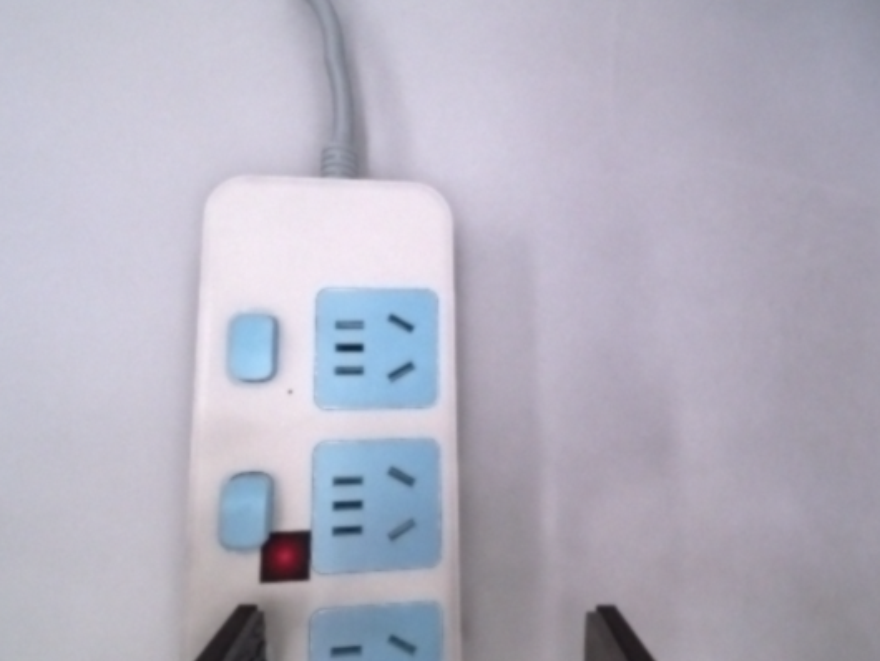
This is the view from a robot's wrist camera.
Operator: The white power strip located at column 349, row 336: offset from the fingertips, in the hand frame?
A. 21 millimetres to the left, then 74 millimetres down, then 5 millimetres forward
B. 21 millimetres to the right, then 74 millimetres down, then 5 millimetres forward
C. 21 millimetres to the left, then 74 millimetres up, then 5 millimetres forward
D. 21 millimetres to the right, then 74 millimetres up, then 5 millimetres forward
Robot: C
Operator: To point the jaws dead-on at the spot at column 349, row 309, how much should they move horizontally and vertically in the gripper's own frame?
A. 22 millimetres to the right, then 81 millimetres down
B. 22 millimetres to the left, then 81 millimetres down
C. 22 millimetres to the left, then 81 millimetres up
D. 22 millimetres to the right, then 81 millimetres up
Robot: C
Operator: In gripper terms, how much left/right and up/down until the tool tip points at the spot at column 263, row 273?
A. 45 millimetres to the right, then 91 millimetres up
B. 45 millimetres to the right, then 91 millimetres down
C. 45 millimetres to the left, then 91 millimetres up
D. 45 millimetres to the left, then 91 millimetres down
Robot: C
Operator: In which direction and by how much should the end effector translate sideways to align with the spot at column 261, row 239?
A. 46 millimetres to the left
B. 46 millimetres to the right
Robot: A
